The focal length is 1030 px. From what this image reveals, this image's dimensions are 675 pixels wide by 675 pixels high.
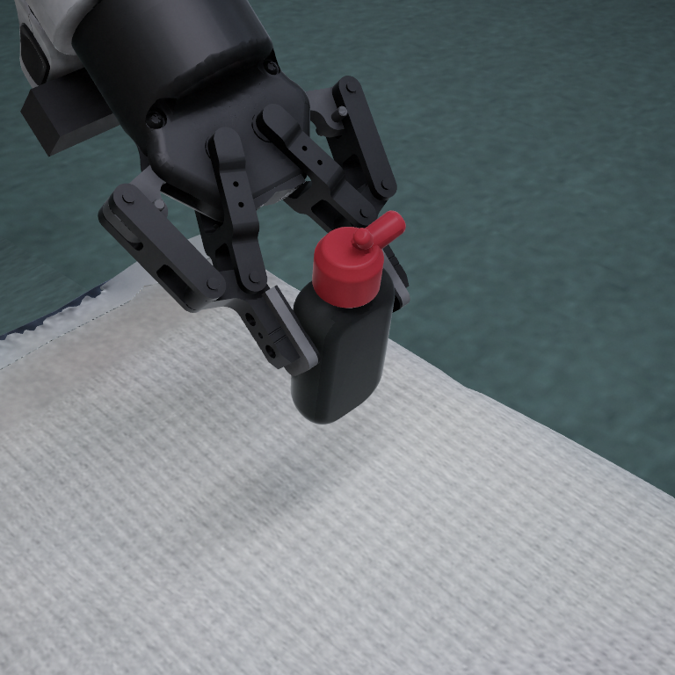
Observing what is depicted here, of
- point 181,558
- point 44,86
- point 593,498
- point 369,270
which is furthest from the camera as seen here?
point 593,498

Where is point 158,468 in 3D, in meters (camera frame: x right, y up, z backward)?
(-0.100, -0.074, -0.576)

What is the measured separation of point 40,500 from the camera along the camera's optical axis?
555mm

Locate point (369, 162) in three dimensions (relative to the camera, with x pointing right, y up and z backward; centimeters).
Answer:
(1.4, 7.9, -46.4)

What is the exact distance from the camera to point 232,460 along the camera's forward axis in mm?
583

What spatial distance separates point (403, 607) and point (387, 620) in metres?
0.011

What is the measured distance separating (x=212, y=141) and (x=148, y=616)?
23.2cm

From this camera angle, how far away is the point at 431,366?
65.9 centimetres

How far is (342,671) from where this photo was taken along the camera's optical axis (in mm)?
477

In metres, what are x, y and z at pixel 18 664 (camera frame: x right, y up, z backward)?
(-0.148, -0.151, -0.474)

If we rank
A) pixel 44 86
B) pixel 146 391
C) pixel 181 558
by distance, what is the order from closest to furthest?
pixel 44 86 → pixel 181 558 → pixel 146 391

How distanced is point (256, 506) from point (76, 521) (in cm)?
9.5

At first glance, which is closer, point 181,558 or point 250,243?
point 250,243

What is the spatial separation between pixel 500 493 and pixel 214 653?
183 millimetres

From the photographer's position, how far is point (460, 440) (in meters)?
0.603

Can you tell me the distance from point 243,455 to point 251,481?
2.1cm

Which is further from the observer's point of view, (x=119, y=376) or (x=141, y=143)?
(x=119, y=376)

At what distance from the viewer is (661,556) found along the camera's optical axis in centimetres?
53.9

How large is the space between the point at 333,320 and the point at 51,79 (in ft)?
0.594

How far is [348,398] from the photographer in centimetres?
47.9

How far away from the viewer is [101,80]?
42.8 centimetres

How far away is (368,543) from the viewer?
1.768ft

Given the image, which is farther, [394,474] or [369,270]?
[394,474]
